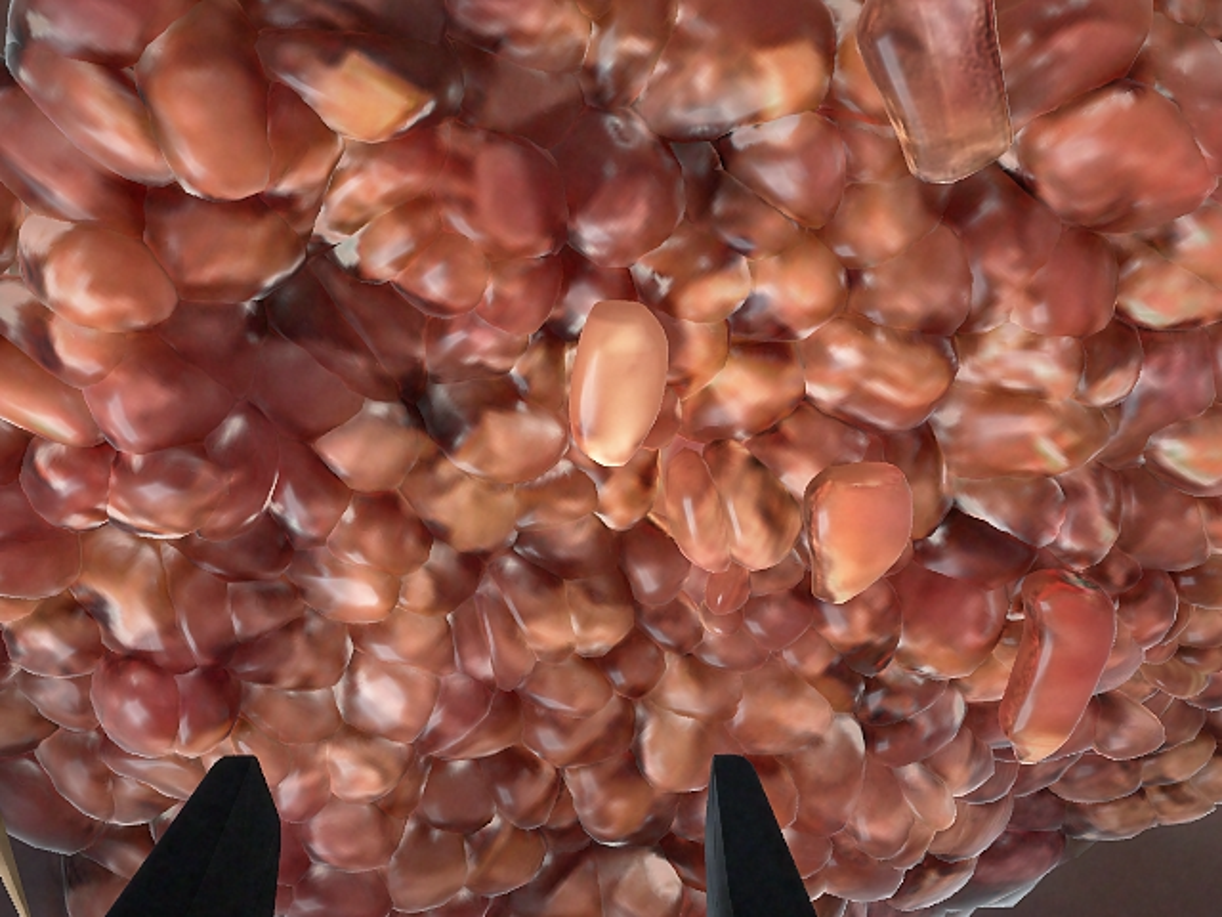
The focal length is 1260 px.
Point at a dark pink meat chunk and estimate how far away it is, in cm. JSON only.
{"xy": [900, 41], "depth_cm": 20.5}
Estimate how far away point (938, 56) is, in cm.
20.7
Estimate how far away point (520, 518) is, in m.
0.266
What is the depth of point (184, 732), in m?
0.255
